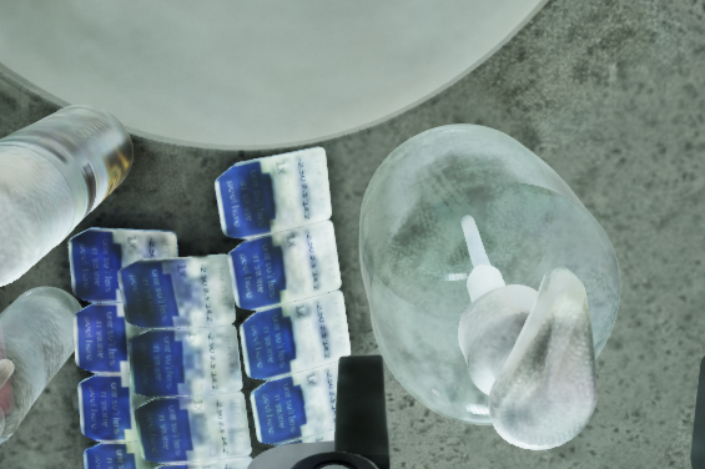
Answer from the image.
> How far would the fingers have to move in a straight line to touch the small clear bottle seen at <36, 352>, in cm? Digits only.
22.5
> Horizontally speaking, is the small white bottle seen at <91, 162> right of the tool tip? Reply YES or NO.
NO.
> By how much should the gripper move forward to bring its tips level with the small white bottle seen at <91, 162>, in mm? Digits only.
167
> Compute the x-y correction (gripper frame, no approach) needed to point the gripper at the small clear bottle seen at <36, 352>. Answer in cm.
left: 14.0, down: 6.1
